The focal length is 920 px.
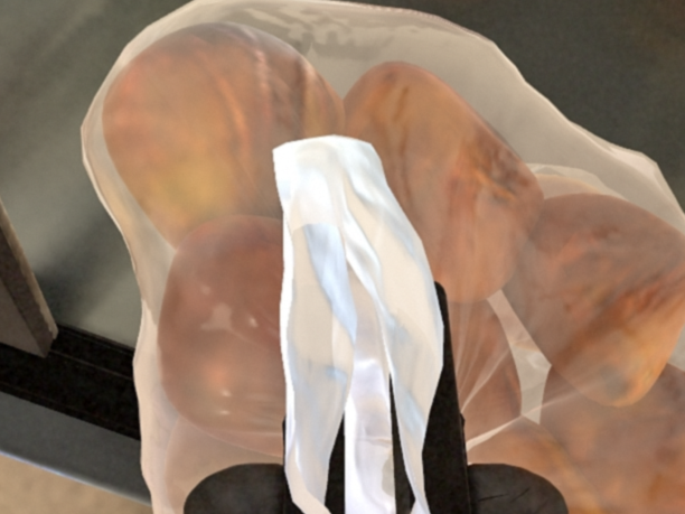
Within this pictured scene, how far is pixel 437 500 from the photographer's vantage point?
9.9cm

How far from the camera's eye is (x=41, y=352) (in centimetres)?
41.6

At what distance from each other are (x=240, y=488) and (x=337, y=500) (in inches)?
0.44

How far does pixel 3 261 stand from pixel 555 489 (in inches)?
9.46

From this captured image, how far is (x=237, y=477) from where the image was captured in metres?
0.10

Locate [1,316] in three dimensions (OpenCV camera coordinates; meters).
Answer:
(-0.137, 0.024, 0.367)

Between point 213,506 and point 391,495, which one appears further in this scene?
point 391,495

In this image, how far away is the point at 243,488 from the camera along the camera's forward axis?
0.337 ft

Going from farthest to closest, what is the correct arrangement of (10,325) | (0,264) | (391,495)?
1. (10,325)
2. (0,264)
3. (391,495)

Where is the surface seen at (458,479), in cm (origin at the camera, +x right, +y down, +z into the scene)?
(1.3, 2.4, 10.1)

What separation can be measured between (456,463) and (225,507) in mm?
26

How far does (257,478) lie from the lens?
4.08 inches

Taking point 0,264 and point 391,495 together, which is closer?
point 391,495

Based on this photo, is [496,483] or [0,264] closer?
[496,483]

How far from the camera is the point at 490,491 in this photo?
102mm

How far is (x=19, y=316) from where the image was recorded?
356 millimetres

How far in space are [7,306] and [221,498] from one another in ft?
0.88

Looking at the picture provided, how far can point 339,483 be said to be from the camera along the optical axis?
0.334 ft

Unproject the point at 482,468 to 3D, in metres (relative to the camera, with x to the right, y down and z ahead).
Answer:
(0.016, 0.024, 0.104)

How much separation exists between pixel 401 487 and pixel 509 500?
0.02m

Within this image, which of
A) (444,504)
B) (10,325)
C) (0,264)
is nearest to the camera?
(444,504)

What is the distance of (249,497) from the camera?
0.10 metres
